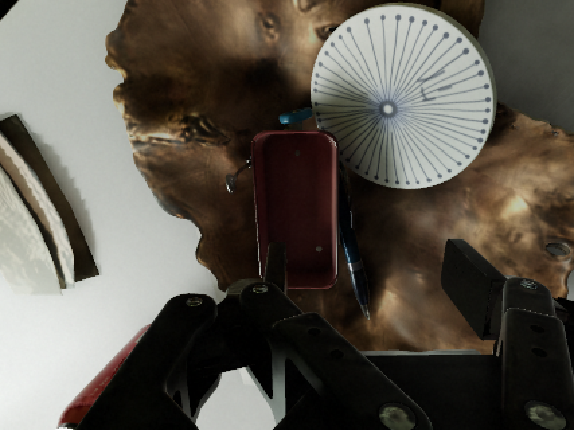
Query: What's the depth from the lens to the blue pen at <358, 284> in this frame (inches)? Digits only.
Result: 11.2
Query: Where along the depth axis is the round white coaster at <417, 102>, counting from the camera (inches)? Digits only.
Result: 8.3
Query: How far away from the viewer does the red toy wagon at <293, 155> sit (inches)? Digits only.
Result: 9.7
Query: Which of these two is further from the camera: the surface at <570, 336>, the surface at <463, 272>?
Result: surface at <463, 272>
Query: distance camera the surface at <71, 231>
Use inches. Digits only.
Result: 15.1
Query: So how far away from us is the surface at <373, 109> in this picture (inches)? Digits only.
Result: 9.0
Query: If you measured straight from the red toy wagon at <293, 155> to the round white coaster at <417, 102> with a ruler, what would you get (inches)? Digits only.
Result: 3.0
